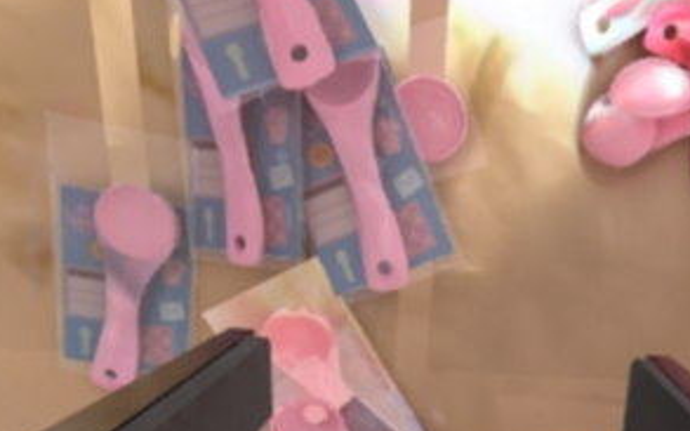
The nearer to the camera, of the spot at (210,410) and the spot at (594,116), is the spot at (210,410).
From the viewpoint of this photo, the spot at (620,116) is 18.6 cm away.
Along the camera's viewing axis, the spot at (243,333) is 7.5 cm out.
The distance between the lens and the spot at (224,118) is 21.9 cm.
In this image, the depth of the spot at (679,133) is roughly 18.6 cm.
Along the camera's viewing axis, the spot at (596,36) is 19.5 cm out.
